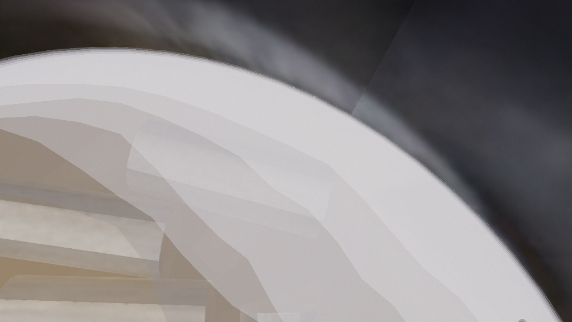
the spot at (362, 39) distance from viewpoint ... 6.7 centimeters
the spot at (272, 65) z-depth ... 9.1 centimeters
deeper object, the spot at (435, 150) vs the spot at (567, 141) ... the spot at (435, 150)
the spot at (508, 121) camera distance ... 6.2 centimeters
the spot at (59, 218) range from camera ... 9.8 centimeters
the spot at (549, 221) depth (from camera) ... 7.4 centimeters
